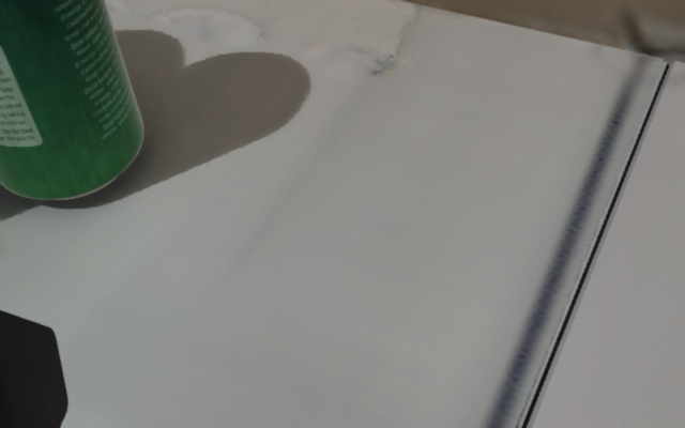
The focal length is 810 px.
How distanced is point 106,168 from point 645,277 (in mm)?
217

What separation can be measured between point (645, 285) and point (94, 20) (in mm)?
227

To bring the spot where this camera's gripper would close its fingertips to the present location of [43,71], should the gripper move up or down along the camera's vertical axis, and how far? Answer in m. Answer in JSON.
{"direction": "up", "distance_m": 0.069}

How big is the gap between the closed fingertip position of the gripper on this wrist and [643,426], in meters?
0.200

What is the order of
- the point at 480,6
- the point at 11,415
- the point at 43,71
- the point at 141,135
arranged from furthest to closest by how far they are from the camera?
the point at 480,6
the point at 141,135
the point at 43,71
the point at 11,415

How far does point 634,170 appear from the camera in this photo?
0.342m

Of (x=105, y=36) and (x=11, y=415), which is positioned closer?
(x=11, y=415)

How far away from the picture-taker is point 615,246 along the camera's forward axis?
0.315 metres

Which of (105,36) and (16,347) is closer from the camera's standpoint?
(16,347)

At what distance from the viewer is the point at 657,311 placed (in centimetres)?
29.4

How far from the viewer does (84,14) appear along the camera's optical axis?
293mm

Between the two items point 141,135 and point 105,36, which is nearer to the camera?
point 105,36

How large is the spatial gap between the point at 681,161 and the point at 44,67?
258mm

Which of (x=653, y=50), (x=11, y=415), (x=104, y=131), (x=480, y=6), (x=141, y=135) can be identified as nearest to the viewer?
(x=11, y=415)

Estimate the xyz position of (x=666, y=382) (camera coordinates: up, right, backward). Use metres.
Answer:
(-0.057, 0.109, -0.274)

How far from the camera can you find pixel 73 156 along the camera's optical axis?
32.1 centimetres

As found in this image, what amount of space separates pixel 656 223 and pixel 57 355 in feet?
0.911

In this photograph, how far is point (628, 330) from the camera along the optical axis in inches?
11.38

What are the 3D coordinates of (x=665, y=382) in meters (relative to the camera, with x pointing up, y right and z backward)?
(-0.057, 0.109, -0.274)

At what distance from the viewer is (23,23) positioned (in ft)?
0.906

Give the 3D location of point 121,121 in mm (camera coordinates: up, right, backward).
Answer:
(38, -90, -332)

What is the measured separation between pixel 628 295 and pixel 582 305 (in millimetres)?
18

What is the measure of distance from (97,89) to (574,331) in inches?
7.85

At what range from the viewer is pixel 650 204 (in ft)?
1.078

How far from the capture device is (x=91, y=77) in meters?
0.307

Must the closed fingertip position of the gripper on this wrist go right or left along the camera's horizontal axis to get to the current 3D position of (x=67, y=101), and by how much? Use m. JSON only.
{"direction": "left", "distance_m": 0.107}

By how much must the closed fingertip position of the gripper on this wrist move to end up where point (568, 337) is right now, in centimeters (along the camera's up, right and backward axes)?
(-2.6, 7.6, -19.3)
